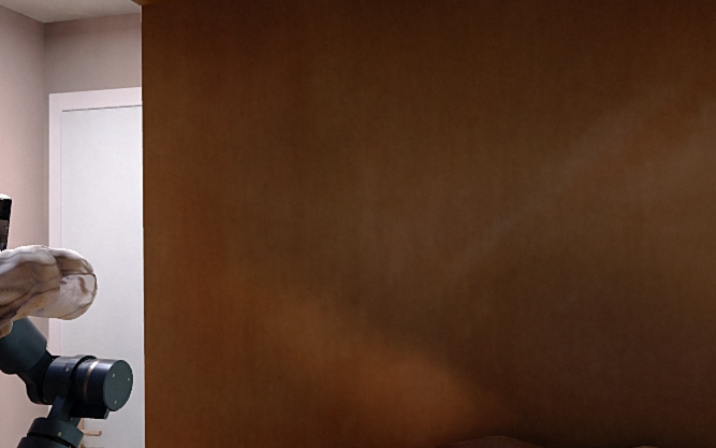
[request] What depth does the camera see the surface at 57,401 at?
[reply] It's 0.92 meters away.
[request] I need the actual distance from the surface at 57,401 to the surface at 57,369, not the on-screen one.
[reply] Straight line: 0.05 meters.
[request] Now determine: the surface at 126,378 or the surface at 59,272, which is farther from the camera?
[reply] Probably the surface at 126,378.
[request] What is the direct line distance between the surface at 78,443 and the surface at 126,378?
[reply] Roughly 0.11 meters.
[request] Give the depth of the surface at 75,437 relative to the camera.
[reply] That's 0.90 meters.
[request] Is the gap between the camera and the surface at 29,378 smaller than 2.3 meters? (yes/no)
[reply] yes
